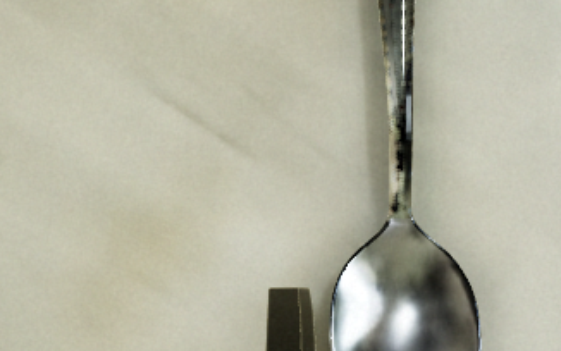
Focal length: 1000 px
Q1. what is distance of the silver spoon at pixel 412,332 to the camera
Round it.
A1. About 0.23 meters

Q2. Which is nearer to us in this shot, the point at 310,315 or the point at 403,126?
A2. The point at 310,315

Q3. what is distance of the point at 410,140 to the camera
Round it.
A3. About 0.23 meters

Q4. the depth at the point at 391,183? Round it.
A4. About 0.23 meters

Q5. Range to the point at 415,246? Round it.
A5. About 0.23 meters

Q6. Estimate the distance between the camera and the point at 400,136. Round it.
A6. About 0.23 meters

Q7. Range to the point at 332,317? Round it.
A7. About 0.23 meters

Q8. So how far is the silver spoon at pixel 412,332 from the point at 400,136? Round it.
A8. About 0.05 meters

